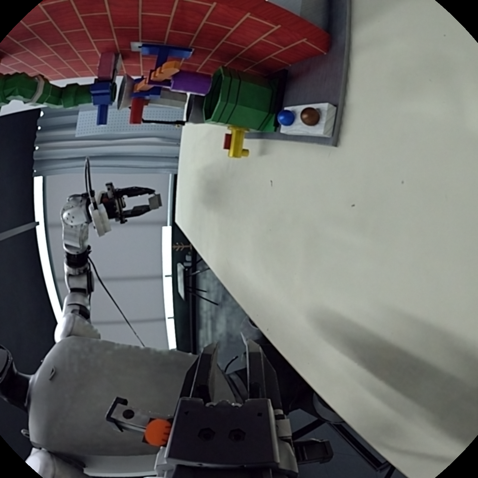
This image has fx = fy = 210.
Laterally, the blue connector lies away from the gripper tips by 0.136 m left.
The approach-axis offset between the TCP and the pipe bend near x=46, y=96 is 0.007 m.
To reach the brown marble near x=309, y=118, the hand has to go right.
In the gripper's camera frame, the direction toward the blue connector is up.
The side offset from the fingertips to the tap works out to 0.006 m left.
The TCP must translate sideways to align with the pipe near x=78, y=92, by 0.164 m left.
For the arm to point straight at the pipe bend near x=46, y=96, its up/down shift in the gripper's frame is 0.214 m up.
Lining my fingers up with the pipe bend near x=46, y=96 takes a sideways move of 0.180 m left.
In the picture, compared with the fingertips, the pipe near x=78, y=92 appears higher.
